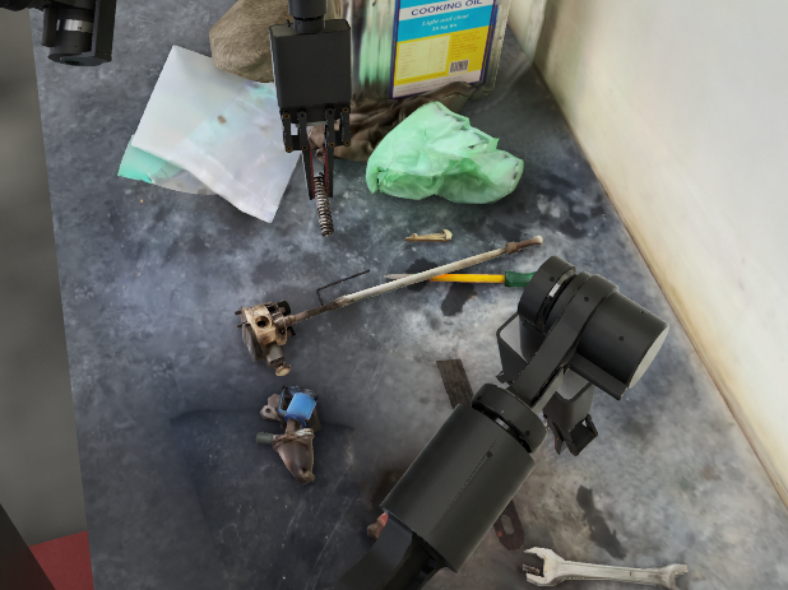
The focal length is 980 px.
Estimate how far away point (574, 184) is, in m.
1.37
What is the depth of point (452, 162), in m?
1.27
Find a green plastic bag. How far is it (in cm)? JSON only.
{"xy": [418, 145], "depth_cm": 124.8}
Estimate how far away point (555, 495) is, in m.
1.08
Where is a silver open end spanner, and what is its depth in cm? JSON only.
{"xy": [578, 570], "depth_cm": 102.4}
